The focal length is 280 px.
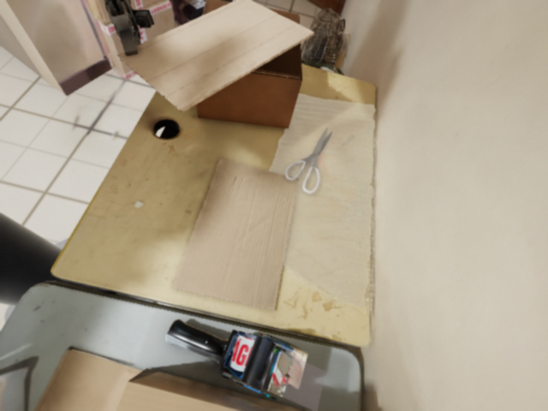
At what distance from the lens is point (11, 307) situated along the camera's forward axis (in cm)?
104.0

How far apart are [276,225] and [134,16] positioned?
53.3 centimetres

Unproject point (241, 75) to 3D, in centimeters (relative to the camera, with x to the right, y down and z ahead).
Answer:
(-5.3, -21.6, 45.9)

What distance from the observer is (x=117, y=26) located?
0.51 m

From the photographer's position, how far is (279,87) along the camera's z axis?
60.6 centimetres

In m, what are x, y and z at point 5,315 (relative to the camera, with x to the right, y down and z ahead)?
(-0.999, 0.410, 1.026)

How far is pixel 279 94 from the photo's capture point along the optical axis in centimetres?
62.3

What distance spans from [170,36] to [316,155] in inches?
15.53

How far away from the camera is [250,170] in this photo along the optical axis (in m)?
0.64

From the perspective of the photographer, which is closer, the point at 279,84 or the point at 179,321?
the point at 179,321

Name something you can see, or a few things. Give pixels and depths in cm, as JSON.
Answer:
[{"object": "brown cardboard sheet", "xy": [222, 57], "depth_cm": 48.2}, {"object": "tape gun", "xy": [293, 375], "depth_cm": 38.1}, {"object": "beige sheet", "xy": [333, 246], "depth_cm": 59.2}, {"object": "scissors", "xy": [316, 153], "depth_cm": 69.0}]

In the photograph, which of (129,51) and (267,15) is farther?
(267,15)

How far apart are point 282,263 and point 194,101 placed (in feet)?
1.10

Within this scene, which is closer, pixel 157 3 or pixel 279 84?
pixel 279 84

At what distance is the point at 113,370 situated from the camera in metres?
0.44

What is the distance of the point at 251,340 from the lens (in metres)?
0.39

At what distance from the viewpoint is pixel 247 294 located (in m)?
0.52

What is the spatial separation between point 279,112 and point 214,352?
1.725ft
